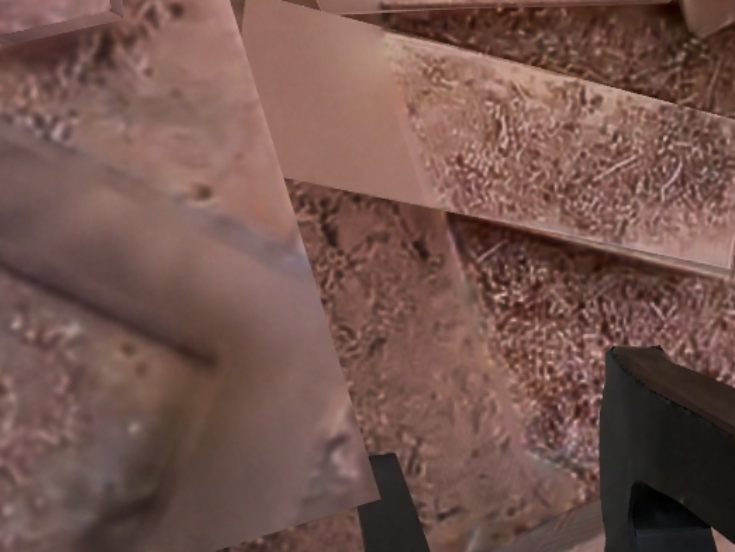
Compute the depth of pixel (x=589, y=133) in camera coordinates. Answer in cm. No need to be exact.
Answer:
Roughly 106 cm from the viewpoint.
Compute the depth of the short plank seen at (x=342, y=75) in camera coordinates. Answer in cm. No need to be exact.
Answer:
Roughly 105 cm from the viewpoint.
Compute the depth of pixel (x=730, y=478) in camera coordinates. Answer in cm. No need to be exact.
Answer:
Roughly 8 cm from the viewpoint.
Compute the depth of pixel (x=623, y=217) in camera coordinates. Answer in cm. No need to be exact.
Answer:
Roughly 107 cm from the viewpoint.
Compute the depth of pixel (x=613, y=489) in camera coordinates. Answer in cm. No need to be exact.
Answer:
Roughly 10 cm from the viewpoint.
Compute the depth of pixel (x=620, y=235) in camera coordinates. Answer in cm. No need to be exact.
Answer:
Roughly 107 cm from the viewpoint.
